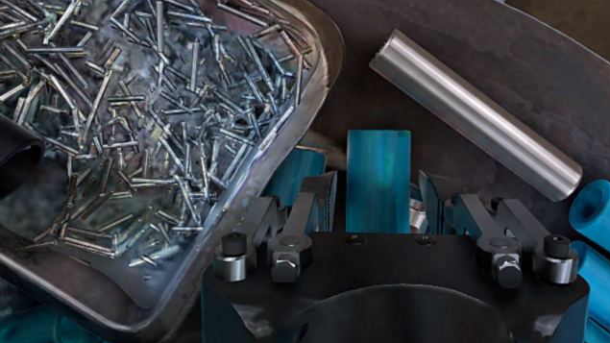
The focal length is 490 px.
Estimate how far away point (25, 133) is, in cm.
21.4
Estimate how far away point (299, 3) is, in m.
0.203
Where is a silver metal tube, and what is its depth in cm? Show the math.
Location: (434, 74)
Edges: (381, 46), (574, 190)
Apparent size = sqrt((574 - 381)^2 + (190 - 46)^2) = 241 px
Real size: about 11.0 cm
Depth = focal length * real size / apparent size = 490 * 11.0 / 241 = 22.4 cm
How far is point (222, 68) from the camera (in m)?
0.225
